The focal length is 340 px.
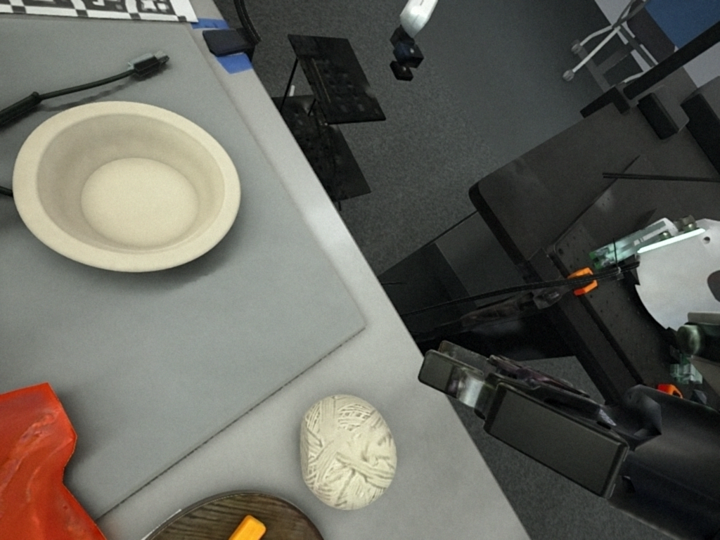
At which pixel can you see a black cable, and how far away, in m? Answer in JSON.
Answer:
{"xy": [140, 67], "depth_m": 0.337}

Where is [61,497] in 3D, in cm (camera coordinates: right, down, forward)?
(-19.4, 14.8, 22.1)

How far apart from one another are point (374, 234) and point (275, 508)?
1134mm

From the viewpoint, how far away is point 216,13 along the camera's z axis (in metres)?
0.42

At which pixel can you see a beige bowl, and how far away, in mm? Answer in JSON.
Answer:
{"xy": [111, 217], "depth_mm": 294}

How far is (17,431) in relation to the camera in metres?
0.21

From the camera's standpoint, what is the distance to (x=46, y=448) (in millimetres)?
214

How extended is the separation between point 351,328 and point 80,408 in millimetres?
229

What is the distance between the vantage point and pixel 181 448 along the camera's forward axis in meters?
0.27

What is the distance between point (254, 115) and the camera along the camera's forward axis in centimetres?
40.0

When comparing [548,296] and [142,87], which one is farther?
[548,296]

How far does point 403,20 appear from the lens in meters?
0.42

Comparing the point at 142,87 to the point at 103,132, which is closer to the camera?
the point at 103,132

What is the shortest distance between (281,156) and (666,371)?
0.60 meters

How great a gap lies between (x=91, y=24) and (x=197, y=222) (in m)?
0.23

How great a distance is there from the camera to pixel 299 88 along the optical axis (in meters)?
1.42

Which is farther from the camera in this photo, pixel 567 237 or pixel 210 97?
pixel 567 237

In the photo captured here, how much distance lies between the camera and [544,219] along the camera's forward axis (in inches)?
19.52

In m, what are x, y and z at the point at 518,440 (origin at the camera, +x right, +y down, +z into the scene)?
(0.080, 0.087, 0.173)
